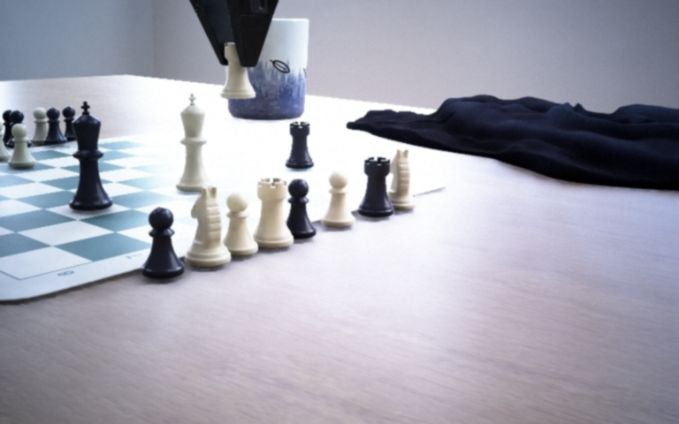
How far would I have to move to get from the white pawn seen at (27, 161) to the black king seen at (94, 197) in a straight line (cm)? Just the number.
16.1

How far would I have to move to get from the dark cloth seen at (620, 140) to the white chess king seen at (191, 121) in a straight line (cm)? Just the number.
34.6

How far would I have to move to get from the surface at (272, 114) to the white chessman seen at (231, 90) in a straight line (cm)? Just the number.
40.6

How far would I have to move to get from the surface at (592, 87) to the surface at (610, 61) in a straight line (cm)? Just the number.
8.5

